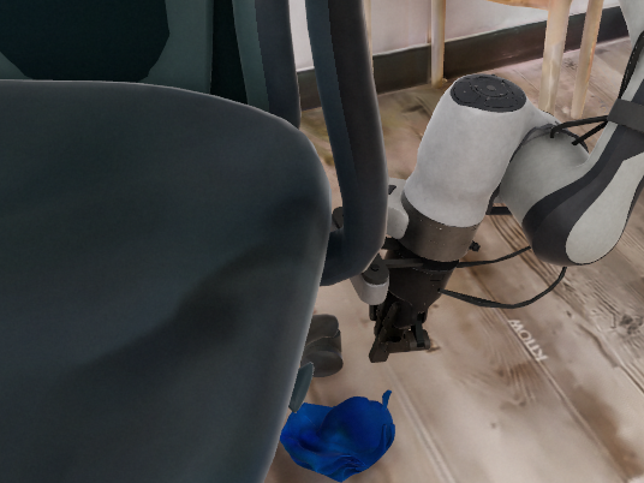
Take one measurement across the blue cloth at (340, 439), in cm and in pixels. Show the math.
Physical size ~ 13.5 cm
Opposite edges: (284, 448), (395, 431)
Size in pixels = sqrt((395 - 284)**2 + (448 - 431)**2) = 112 px
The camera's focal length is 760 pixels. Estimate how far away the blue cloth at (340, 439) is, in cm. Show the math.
Distance from the camera = focal length * physical size / size in pixels = 760 * 13.5 / 112 = 91.6 cm
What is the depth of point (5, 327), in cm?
46.9
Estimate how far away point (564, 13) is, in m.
1.062
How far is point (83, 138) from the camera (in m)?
0.619
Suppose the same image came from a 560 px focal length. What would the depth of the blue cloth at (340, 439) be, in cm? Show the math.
Distance from the camera = focal length * physical size / size in pixels = 560 * 13.5 / 112 = 67.5 cm
